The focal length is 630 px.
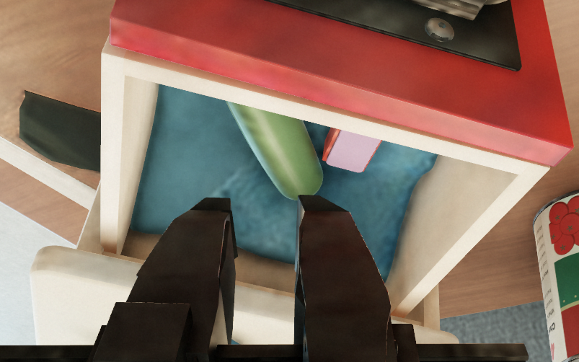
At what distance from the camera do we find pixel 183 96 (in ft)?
0.72

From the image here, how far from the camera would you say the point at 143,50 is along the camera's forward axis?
144 millimetres

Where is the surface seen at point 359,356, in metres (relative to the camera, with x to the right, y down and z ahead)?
(0.011, 0.028, 0.102)

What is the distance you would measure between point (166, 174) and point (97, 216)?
0.03 m

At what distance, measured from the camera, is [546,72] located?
6.49 inches

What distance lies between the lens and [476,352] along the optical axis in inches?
4.40

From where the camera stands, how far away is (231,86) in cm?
14.7

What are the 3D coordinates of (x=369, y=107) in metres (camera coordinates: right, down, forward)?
(0.019, -0.017, 0.149)

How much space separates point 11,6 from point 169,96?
0.270 ft

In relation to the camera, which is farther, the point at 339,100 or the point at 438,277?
the point at 438,277

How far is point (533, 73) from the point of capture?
0.16m

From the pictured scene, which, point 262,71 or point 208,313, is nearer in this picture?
point 208,313

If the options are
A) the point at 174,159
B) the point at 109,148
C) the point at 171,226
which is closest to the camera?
the point at 171,226

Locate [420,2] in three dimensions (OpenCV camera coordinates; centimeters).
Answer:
(3.4, -4.7, 16.4)

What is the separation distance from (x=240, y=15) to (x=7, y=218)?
180.3 cm

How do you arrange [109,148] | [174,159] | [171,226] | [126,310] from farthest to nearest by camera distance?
[174,159] → [109,148] → [171,226] → [126,310]

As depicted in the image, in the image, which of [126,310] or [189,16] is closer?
[126,310]

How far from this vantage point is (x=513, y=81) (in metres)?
0.16

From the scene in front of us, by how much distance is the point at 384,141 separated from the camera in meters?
0.22

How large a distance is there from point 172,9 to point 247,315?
10.7cm

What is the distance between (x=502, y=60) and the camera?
161mm

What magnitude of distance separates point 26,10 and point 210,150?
0.09 m

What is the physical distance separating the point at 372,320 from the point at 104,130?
92 mm
